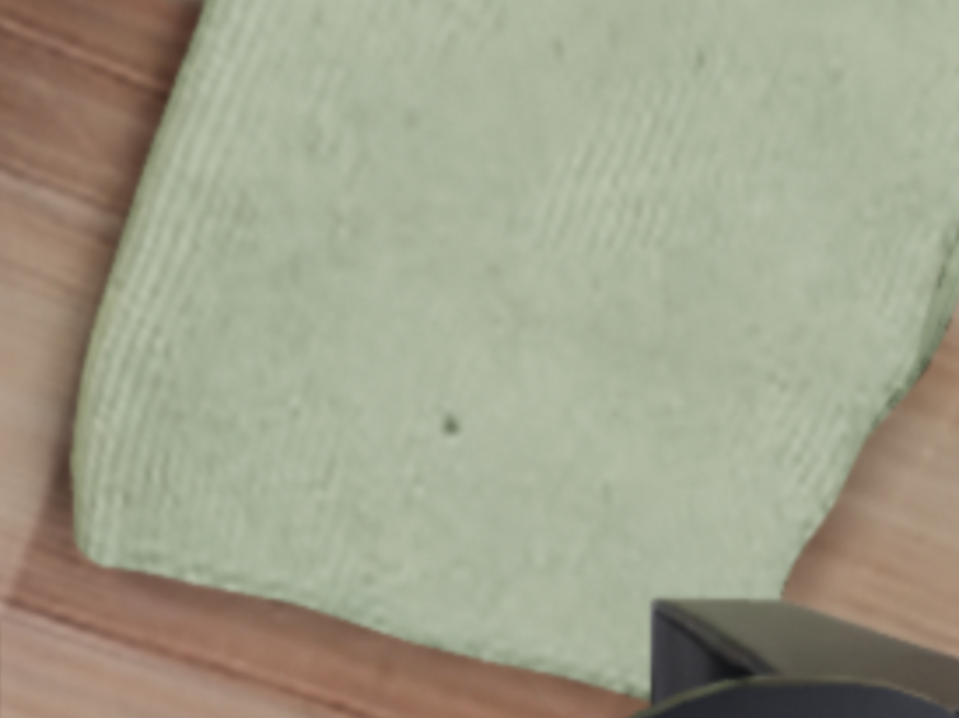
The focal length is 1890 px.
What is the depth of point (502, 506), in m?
0.25
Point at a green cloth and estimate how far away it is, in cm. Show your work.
Position in the image: (533, 337)
Edges: (160, 126), (916, 384)
Size in pixels = sqrt((916 - 160)**2 + (384 - 126)**2) = 799 px
True size ~ 10.5 cm
Depth = focal length * true size / size in pixels = 1890 * 10.5 / 799 = 24.8 cm
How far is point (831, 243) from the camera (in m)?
0.24
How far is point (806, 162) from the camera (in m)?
0.24
